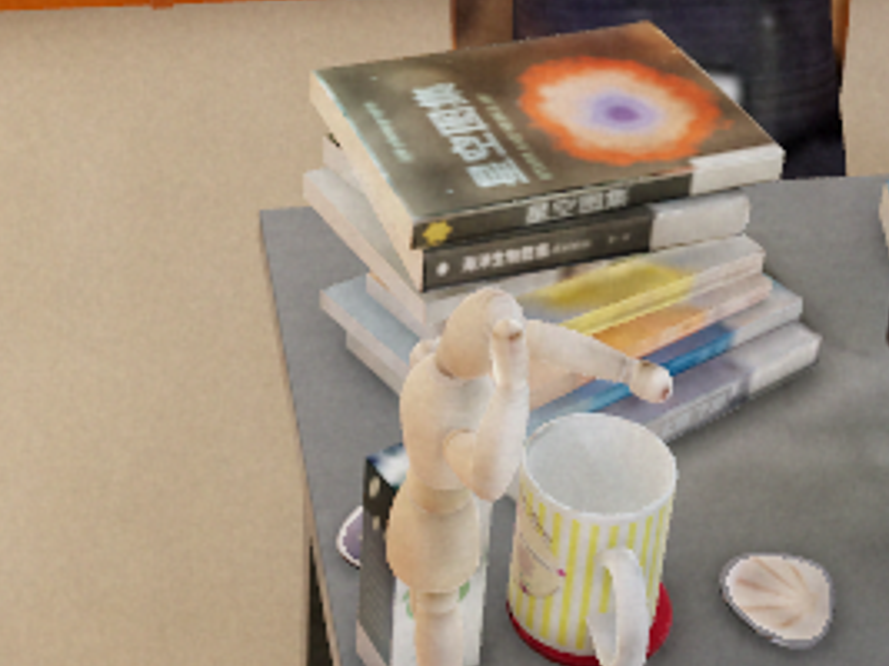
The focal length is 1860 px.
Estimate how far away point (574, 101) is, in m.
1.116
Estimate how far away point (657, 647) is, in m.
0.953
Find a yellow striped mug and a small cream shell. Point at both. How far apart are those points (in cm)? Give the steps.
Yellow striped mug: pixel (574, 541), depth ≈ 90.7 cm
Small cream shell: pixel (780, 594), depth ≈ 98.8 cm
Gap in the image plane ≈ 12.5 cm
Depth gap = 98.8 - 90.7 = 8.1 cm
Distance = sqrt(gap in the image plane^2 + depth gap^2) = sqrt(12.5^2 + 8.1^2) = 14.9 cm
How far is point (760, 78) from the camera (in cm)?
172.7
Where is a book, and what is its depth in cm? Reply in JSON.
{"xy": [541, 244], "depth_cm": 103.6}
